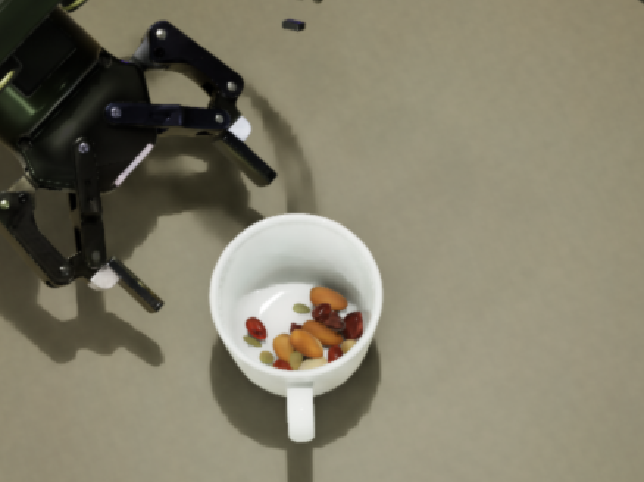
1. the depth at the white mug at column 258, row 263? (Unit: cm) Roughly is fine.
100 cm
2. Under 40 cm from the camera, pixel column 391, row 235? Return a boolean.
False
3. Find the depth of pixel column 635, row 274. (Unit: cm) Roughly is fine.
103 cm
4. Give the 3D distance separating the almond at column 303, row 346 and pixel column 635, row 274. (Unit: cm) Roughly is fine.
19 cm
5. Depth to the almond at column 303, row 346, please. (Unit: cm) Roughly is fine.
99 cm
6. Tell me the distance from the viewpoint to pixel column 302, row 406. (Unit: cm) Roughly is fine.
94 cm
7. camera to pixel column 263, row 459 distance pls
(Unit: cm) Roughly is fine.
100 cm
8. Say whether pixel column 594, row 360 is located less than 66 cm from the camera that shot this. Return a boolean.
False
